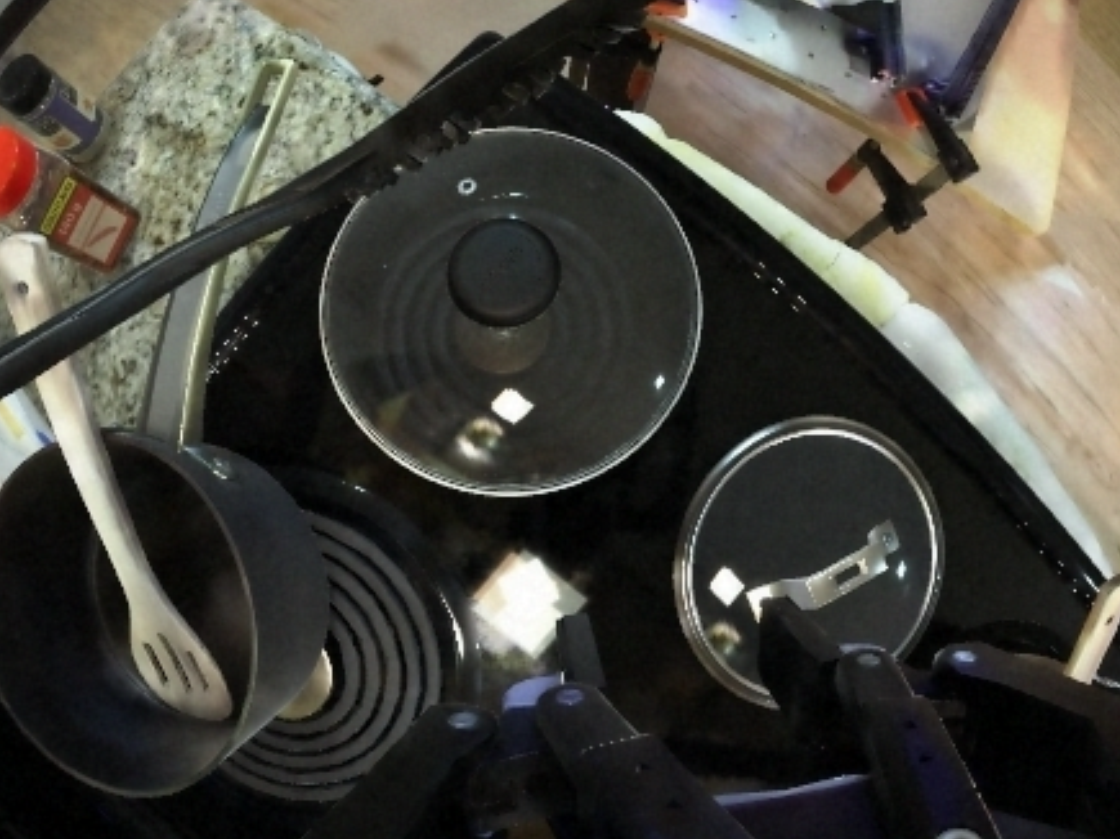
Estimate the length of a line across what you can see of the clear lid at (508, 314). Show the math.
Actual span ≈ 20.4 cm
Endpoints: (341, 398), (681, 228)
Apparent span = √((681 - 341)² + (398 - 228)²) = 380 px
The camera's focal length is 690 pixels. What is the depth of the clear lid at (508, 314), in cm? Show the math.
Depth = focal length · actual span / apparent span = 690 · 20.4 / 380 = 37.0 cm
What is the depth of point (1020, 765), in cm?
8.9
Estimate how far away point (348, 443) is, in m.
0.39
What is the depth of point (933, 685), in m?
0.11
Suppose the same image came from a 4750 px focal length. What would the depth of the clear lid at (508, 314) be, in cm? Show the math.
Depth = focal length · actual span / apparent span = 4750 · 20.4 / 380 = 255.0 cm
